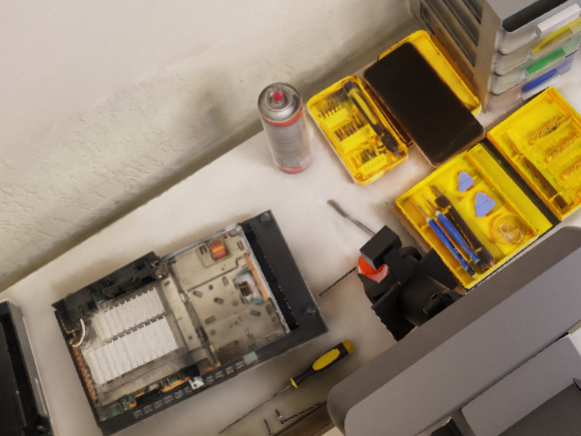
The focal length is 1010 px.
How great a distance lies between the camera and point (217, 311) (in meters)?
1.249

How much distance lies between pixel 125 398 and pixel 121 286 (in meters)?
0.137

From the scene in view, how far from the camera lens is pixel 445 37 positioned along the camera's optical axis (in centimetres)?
133.8

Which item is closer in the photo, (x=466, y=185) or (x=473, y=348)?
(x=473, y=348)

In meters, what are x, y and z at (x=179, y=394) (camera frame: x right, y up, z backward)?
(-0.139, -0.220, -1.257)

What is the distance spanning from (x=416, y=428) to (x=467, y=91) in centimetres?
89.5

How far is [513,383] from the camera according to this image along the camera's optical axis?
20.21 inches

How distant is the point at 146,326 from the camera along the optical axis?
4.065 ft

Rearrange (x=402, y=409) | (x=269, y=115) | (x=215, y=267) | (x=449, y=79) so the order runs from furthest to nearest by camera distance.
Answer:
(x=449, y=79) → (x=215, y=267) → (x=269, y=115) → (x=402, y=409)

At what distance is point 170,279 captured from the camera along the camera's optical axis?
1.261 meters

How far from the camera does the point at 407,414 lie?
1.651ft

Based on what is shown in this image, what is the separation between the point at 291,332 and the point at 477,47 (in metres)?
0.415

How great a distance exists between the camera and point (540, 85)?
4.274 ft

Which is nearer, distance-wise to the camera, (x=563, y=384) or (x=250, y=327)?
(x=563, y=384)

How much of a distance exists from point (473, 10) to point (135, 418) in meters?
0.633

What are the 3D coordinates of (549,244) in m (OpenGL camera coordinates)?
(0.139, -0.014, -0.543)

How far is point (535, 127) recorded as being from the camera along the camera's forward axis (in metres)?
1.324
